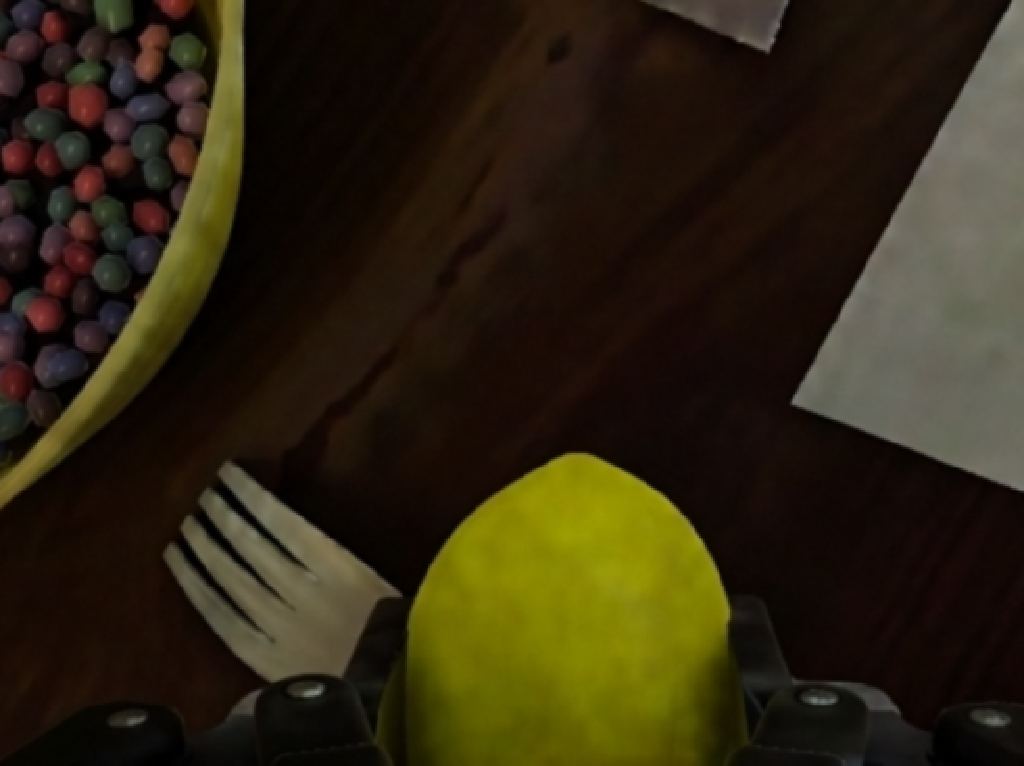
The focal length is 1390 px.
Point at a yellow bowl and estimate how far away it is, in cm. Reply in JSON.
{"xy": [206, 227], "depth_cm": 20.3}
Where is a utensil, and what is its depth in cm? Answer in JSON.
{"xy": [331, 611], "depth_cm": 22.9}
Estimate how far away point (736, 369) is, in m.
0.239
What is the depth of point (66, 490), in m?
0.257
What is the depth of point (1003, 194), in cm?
23.4
